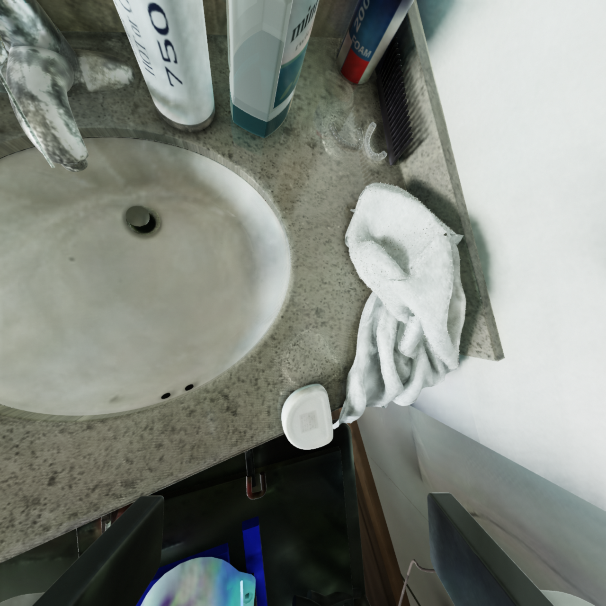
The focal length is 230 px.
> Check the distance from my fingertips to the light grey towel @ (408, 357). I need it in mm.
343 mm, roughly.
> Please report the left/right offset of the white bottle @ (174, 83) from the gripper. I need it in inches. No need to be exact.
I'd say 5 in to the left.
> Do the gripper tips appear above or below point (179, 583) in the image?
The gripper tips appear above point (179, 583) in the image.
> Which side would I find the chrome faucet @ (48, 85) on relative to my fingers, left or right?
left
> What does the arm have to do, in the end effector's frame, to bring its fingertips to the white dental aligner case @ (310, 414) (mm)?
Measured from the fingertips in the gripper frame, the white dental aligner case @ (310, 414) lies 12 mm to the right, 48 mm down and 229 mm forward.
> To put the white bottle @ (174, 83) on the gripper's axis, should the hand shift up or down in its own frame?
In the gripper frame, the vertical direction toward the white bottle @ (174, 83) is up.
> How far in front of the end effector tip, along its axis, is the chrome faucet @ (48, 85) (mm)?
Approximately 88 mm.
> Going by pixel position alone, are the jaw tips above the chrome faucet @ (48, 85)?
No.
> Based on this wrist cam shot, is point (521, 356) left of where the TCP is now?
no
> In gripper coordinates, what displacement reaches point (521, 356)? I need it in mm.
In the gripper's own frame, the offset from the fingertips to point (521, 356) is 302 mm to the right, 27 mm up and 229 mm forward.
